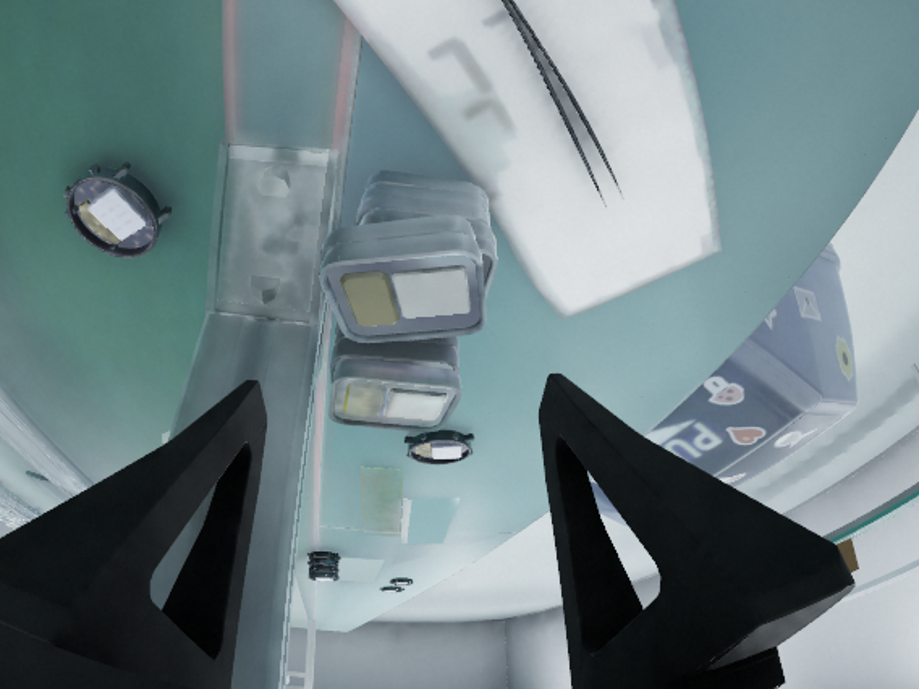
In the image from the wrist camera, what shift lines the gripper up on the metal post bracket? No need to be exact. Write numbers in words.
five centimetres left and one centimetre up
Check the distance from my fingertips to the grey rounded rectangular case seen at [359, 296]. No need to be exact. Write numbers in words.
four centimetres
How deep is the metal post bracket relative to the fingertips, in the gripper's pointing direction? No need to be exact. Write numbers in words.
seven centimetres
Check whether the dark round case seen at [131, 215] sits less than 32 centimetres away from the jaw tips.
yes
